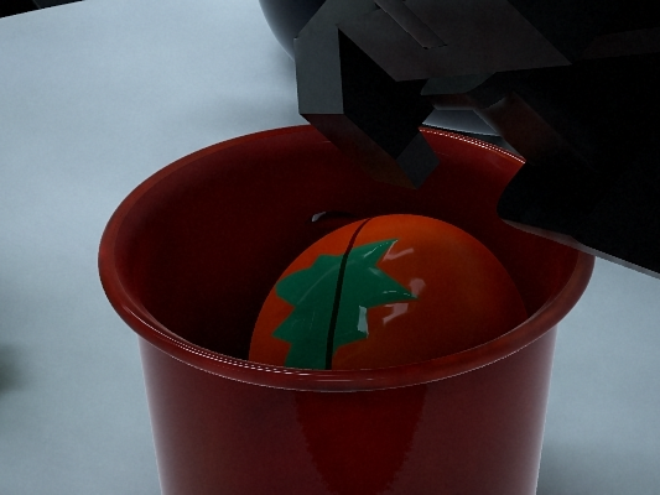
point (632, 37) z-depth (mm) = 102
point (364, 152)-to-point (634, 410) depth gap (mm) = 105
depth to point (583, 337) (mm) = 311
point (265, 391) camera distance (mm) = 176
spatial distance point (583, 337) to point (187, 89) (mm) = 220
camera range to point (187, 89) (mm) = 462
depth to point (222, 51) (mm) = 498
